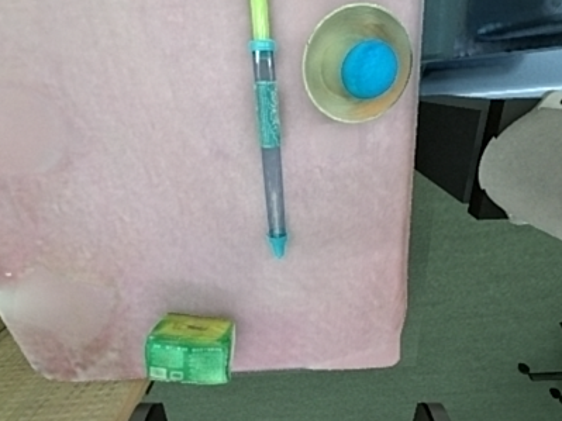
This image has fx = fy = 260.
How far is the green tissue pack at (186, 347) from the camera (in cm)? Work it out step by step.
Physical span ≈ 13.5 cm
Edges: (145, 344), (233, 352)
Span in the image = √((233 − 145)² + (352 − 344)²) = 88 px
Depth = focal length × physical span / span in the image = 260 × 13.5 / 88 = 39.9 cm
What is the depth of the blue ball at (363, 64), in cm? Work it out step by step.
Physical span ≈ 5.9 cm
Edges: (350, 50), (388, 89)
Span in the image = √((388 − 350)² + (89 − 50)²) = 54 px
Depth = focal length × physical span / span in the image = 260 × 5.9 / 54 = 28.4 cm
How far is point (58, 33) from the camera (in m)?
0.312
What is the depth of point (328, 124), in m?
0.353
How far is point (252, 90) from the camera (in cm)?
33.7
